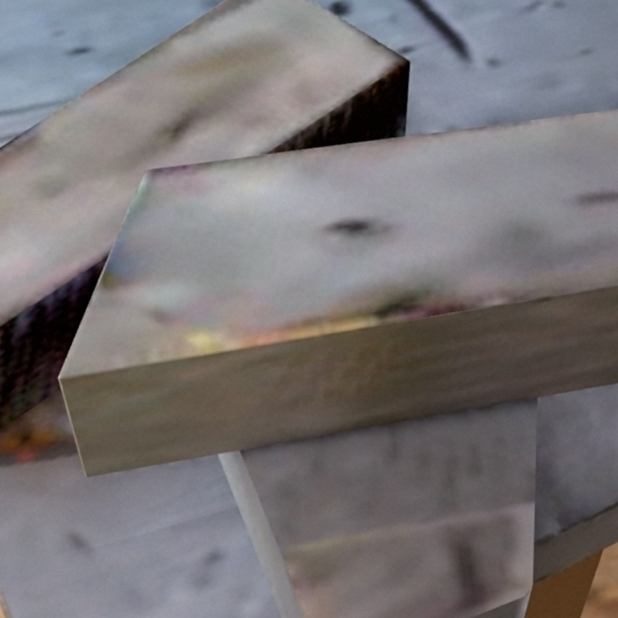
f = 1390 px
is the wood block at 560,278 nearer to camera compared to the spot at 83,151
[a] No [b] Yes
Answer:
[b] Yes
Give me the depth of the spot at 131,277.
[a] 9 cm [b] 29 cm [c] 13 cm [d] 20 cm
Answer:
[b] 29 cm
Please determine how far apart the wood block at 560,278 and the spot at 134,67 are.
[a] 31 cm [b] 15 cm
Answer:
[b] 15 cm
What distance separates the spot at 324,273 from the camera?
[a] 29 cm [b] 7 cm [c] 14 cm
Answer:
[a] 29 cm
What distance is the spot at 286,523 from the camera at?
[a] 30 cm [b] 59 cm [c] 115 cm
Answer:
[a] 30 cm
How far from the camera would you say the spot at 134,67 is?
[a] 72 cm [b] 38 cm
Answer:
[b] 38 cm
